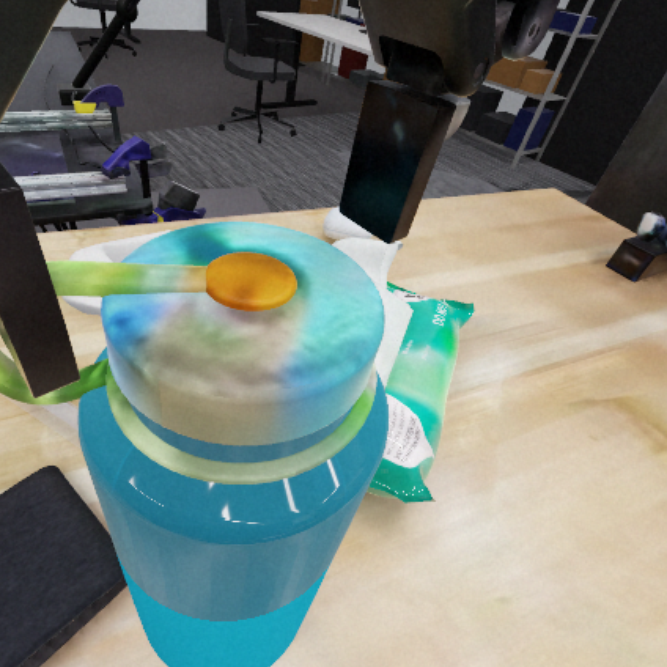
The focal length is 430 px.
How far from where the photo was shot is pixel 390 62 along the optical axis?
107 millimetres

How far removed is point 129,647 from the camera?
0.21 metres

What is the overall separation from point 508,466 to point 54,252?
47.1cm

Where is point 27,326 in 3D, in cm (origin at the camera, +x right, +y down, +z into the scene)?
(-4.5, -0.1, 5.8)

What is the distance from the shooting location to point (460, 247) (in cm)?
59.3

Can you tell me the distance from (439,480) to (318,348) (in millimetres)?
263

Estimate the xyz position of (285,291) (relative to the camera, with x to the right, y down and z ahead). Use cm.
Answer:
(-1.2, -1.0, 9.9)

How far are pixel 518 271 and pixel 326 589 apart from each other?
1.494 ft

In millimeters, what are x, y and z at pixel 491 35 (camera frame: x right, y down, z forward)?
(31, -61, 93)

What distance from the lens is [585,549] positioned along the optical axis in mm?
307

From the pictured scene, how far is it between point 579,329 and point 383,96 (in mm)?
467

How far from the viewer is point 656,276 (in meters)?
0.63

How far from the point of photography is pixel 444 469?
0.33 metres

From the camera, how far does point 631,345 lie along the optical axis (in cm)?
49.7

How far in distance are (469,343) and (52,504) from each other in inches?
14.66

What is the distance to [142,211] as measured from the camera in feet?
2.17

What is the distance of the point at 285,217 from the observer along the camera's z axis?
56.9 centimetres

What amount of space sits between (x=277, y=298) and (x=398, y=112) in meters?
0.05
